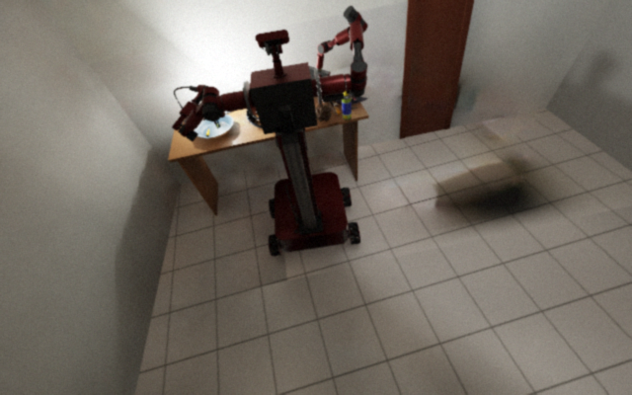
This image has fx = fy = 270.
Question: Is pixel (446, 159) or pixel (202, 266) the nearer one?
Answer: Pixel (202, 266)

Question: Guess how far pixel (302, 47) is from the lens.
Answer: ~2.08 m

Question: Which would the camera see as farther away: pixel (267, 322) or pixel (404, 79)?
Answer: Pixel (404, 79)

